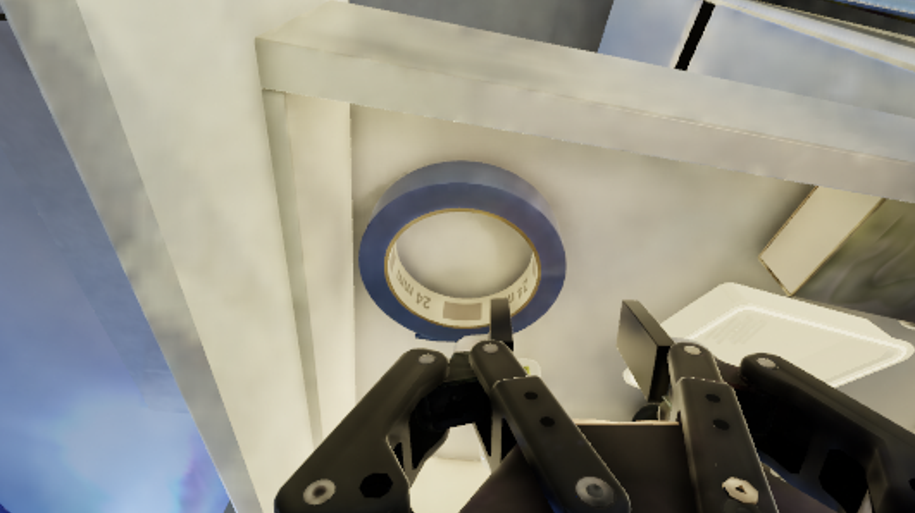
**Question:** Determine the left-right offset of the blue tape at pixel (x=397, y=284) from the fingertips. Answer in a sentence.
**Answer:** The lateral shift required before the jaws line up with the blue tape is 8.0 centimetres left.

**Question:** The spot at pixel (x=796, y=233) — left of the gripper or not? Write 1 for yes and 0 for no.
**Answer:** 0

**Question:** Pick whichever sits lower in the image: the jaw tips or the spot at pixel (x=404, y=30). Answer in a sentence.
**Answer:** The jaw tips are lower in the image.

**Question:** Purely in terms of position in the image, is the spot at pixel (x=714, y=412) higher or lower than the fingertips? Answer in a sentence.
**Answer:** In the image, the spot at pixel (x=714, y=412) appears lower than the fingertips.

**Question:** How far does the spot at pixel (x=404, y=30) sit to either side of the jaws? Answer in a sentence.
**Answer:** The lateral shift required before the jaws line up with the spot at pixel (x=404, y=30) is 6.0 centimetres left.

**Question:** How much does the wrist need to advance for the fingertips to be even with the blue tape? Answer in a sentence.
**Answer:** Counting only the direction the gripper points, the blue tape is ahead of the jaw tips by 5.9 centimetres.

